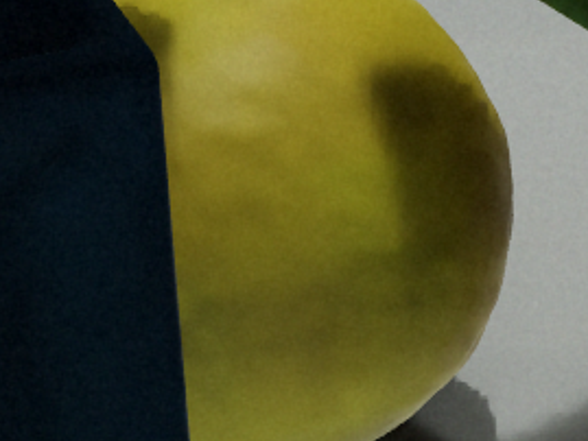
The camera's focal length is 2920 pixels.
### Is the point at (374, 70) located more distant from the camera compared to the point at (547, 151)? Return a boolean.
False

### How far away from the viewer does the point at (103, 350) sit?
14.0 centimeters.

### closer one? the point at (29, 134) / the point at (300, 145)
The point at (29, 134).

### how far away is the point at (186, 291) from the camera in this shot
27.0 centimeters.

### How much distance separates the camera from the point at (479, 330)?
29.3 centimeters.

